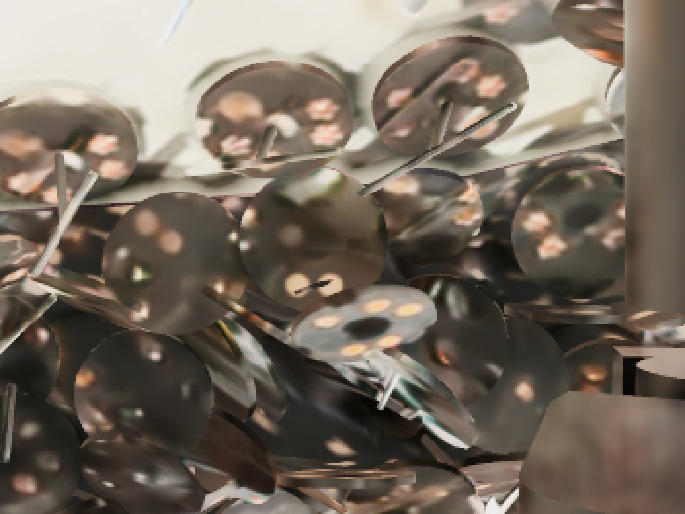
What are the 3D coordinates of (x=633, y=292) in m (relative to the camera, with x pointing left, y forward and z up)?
(-0.016, 0.073, -0.002)

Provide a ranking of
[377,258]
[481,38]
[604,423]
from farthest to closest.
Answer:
[377,258] > [481,38] > [604,423]

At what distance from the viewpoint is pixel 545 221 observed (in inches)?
8.89

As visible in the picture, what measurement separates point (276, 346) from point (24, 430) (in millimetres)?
51

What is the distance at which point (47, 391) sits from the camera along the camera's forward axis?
24.2 centimetres

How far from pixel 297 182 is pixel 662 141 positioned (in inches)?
5.98

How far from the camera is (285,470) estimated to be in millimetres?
257

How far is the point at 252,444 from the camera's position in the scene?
240mm

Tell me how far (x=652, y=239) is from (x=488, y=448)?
0.568 feet

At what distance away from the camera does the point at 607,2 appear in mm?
177

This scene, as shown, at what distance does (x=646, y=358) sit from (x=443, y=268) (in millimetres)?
162

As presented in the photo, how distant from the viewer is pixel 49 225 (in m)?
0.225

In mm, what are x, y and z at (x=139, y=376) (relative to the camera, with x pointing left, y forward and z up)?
(37, 238, -22)

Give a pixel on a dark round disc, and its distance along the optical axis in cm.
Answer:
(289,137), 21.2 cm

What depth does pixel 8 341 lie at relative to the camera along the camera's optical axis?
220 millimetres

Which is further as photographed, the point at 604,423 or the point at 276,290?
the point at 276,290

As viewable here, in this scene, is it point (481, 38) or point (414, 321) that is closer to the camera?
point (481, 38)

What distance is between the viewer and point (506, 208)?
9.18 inches
